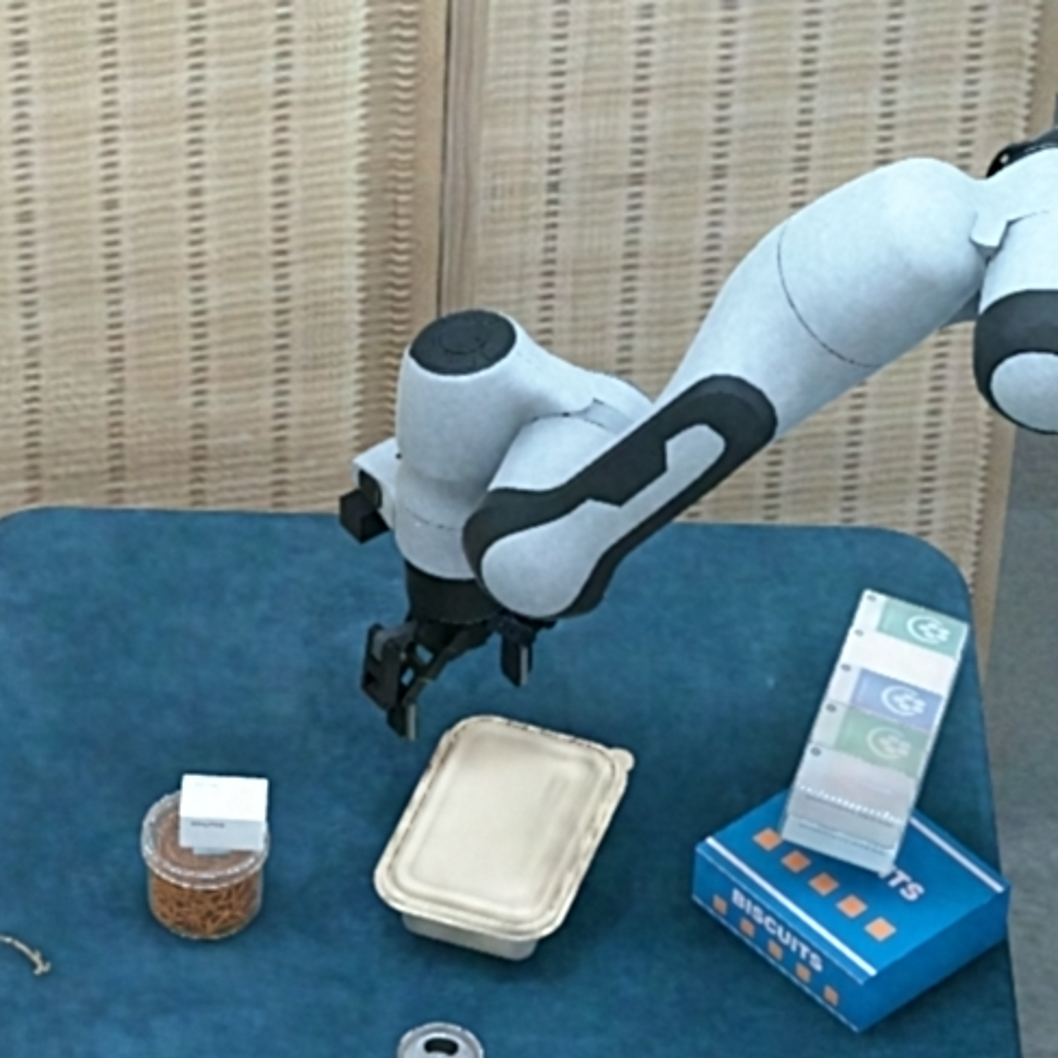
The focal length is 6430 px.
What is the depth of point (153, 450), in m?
4.966
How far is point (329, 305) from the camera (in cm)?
489.7
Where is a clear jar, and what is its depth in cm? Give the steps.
Pixel: (211, 907)
Opposite edges: (147, 896), (260, 900)
Size in pixels = √((260 - 147)² + (900 - 896)²) = 113 px
True size ≈ 7.6 cm
Distance = focal length × true size / size in pixels = 6430 × 7.6 / 113 = 432.5 cm
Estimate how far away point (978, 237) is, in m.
3.917
